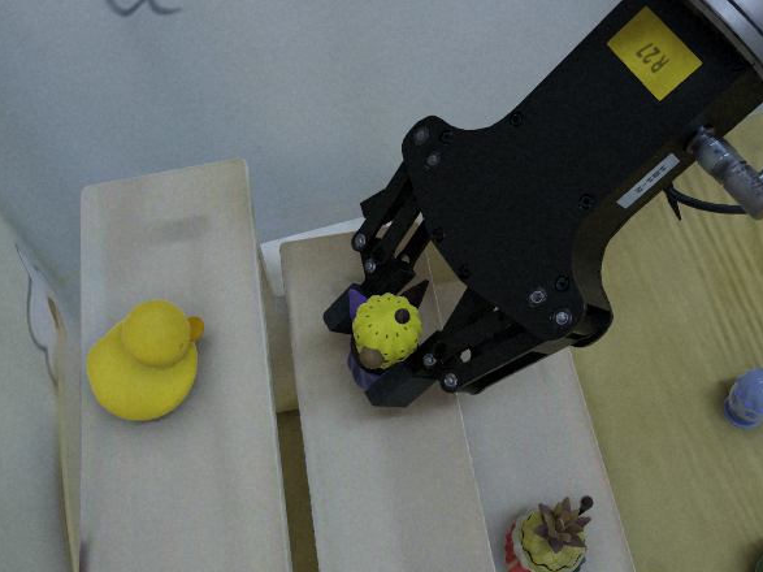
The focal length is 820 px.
What's the distance from my viewpoint to the yellow figurine at pixel x=549, y=534? -> 30.6 cm
Estimate the distance from the camera to the yellow duck figurine at pixel x=122, y=384. -> 25.4 cm
the yellow duck figurine at pixel x=122, y=384, width -> 4.0 cm
Between the yellow figurine at pixel x=549, y=534 and the yellow duck figurine at pixel x=122, y=384, how far is it? -> 16.4 cm
